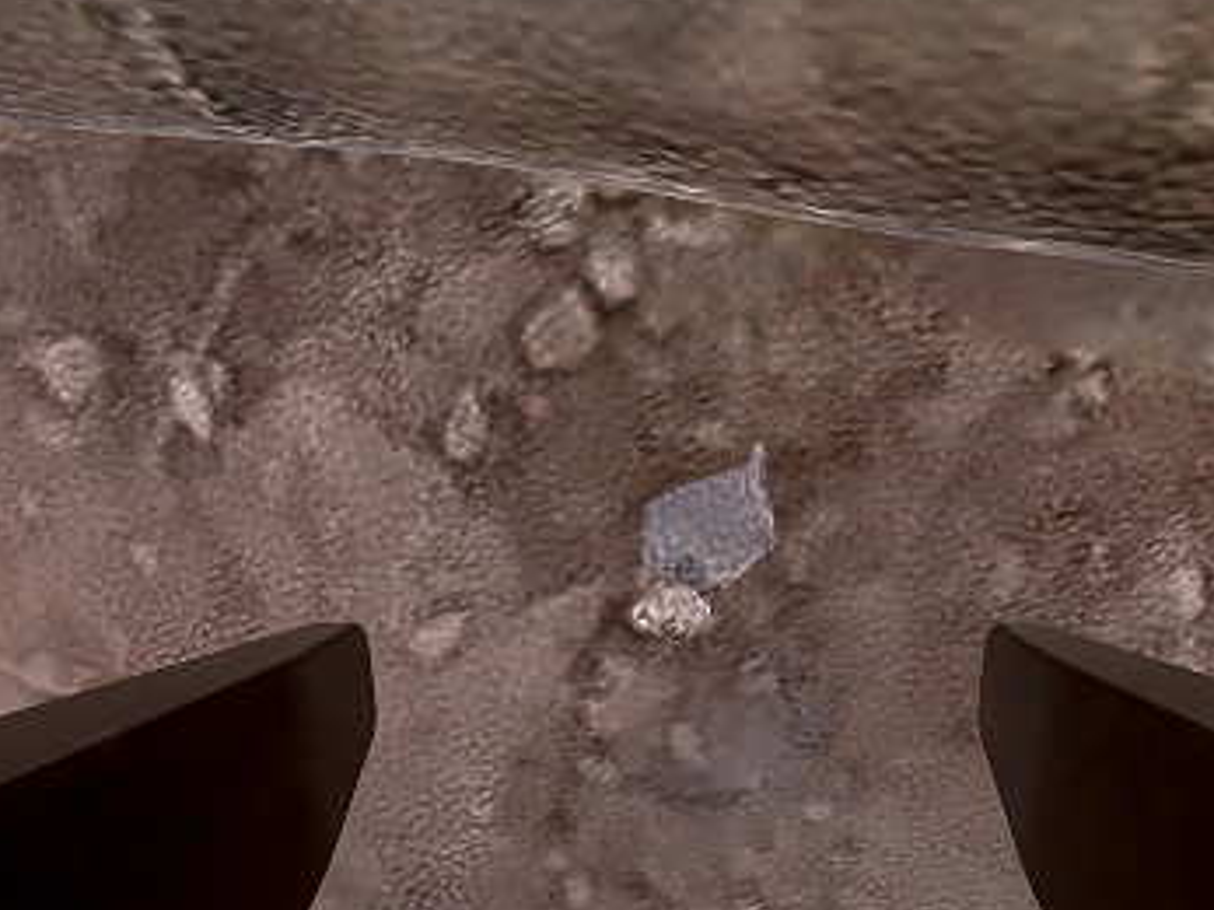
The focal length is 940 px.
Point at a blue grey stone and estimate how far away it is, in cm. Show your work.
Position in the image: (690, 547)
Opposite edges: (648, 566), (771, 500)
Apparent size = sqrt((771 - 648)**2 + (566 - 500)**2) = 140 px
Actual size ~ 2.2 cm
Depth = focal length * actual size / apparent size = 940 * 2.2 / 140 = 14.8 cm
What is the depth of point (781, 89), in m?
0.076
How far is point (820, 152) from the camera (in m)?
0.081
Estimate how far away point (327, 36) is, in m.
0.081
